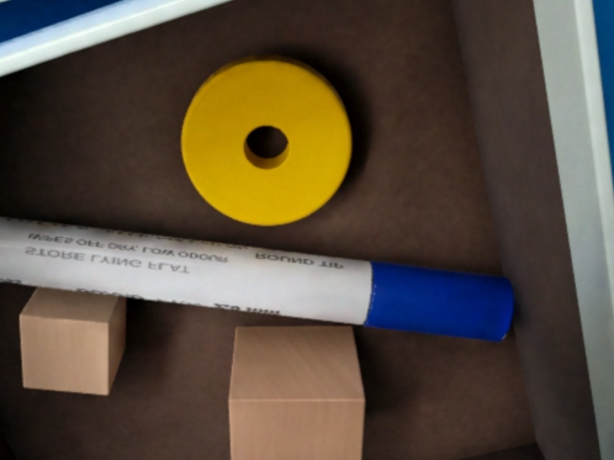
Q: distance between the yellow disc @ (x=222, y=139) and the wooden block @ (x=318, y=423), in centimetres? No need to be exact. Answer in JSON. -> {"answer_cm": 6}
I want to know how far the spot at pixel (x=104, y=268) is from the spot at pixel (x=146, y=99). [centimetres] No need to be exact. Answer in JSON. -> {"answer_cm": 4}
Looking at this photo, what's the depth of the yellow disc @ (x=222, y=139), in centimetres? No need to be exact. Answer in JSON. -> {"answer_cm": 15}
